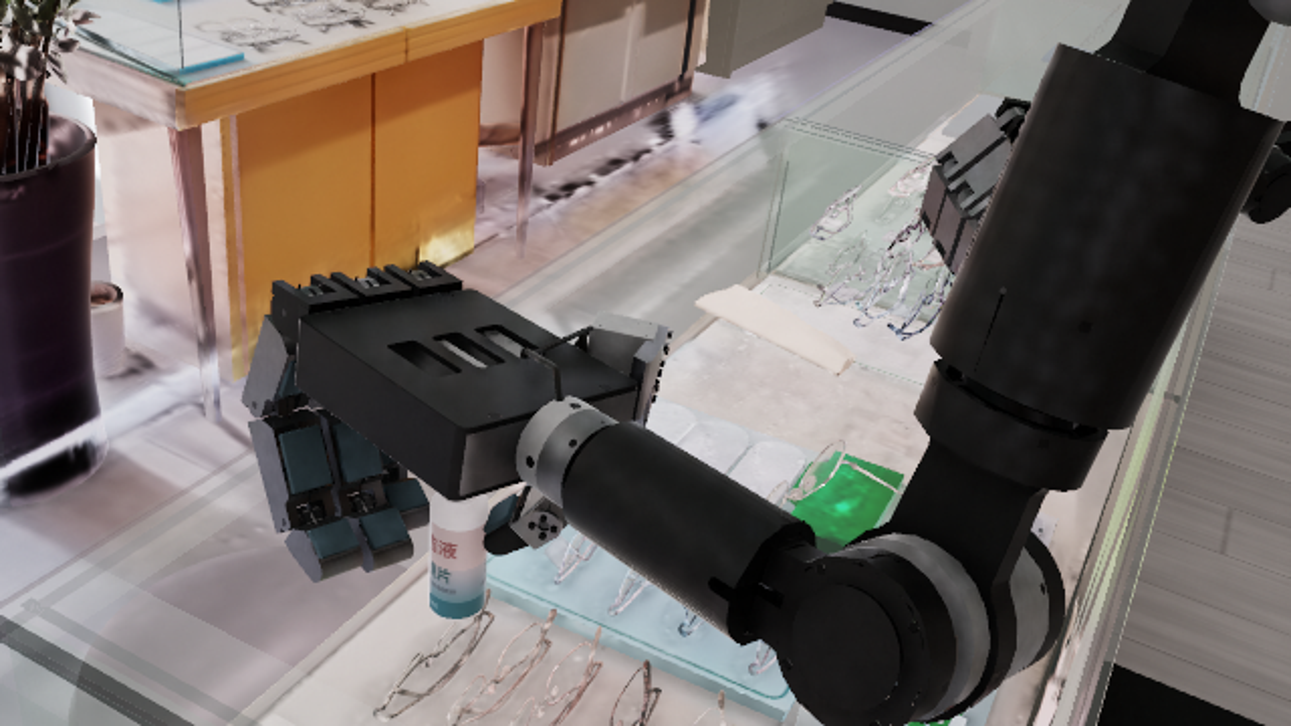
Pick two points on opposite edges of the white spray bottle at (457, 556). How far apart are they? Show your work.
True size ≈ 3.1 cm
Edge pixels: (430, 556), (488, 557)
Size in the image = √((488 - 430)² + (557 - 556)²) = 58 px
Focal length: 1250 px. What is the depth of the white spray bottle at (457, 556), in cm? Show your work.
Depth = focal length × true size / size in the image = 1250 × 3.1 / 58 = 66.8 cm
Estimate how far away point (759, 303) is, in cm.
107.5
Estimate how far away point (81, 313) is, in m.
2.151
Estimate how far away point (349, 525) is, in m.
0.617
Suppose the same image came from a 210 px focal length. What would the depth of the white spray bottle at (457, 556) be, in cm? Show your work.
Depth = focal length × true size / size in the image = 210 × 3.1 / 58 = 11.2 cm
